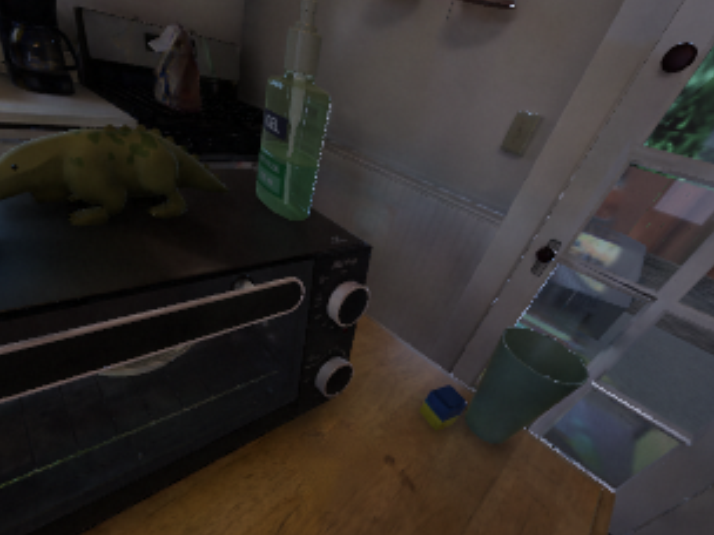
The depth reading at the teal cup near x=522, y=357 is 17.7 inches.
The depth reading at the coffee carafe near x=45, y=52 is 48.1 inches.
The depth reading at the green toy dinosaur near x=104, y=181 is 8.8 inches.
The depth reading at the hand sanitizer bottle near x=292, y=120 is 11.4 inches.
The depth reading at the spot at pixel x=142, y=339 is 6.2 inches.
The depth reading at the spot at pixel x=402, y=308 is 68.9 inches.
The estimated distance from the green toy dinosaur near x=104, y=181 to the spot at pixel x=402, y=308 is 62.7 inches.
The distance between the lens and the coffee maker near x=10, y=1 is 44.8 inches.
